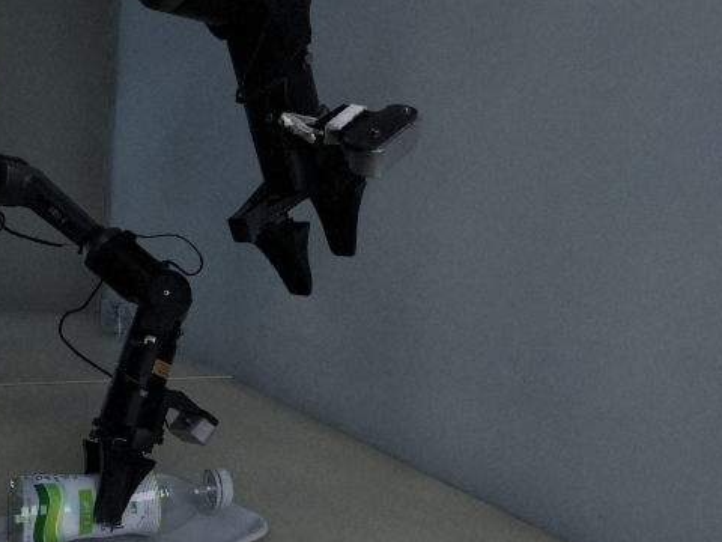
(1) Which is the more faraway one, the point at (6, 414) or the point at (14, 197)?
Solution: The point at (6, 414) is more distant.
(2) The point at (465, 387) from the clear bottle at (167, 490), distance?
Solution: About 43.5 centimeters apart.
(3) Q: distance between the point at (698, 307) and the point at (14, 197)?
Solution: Straight line: 68.2 centimeters.
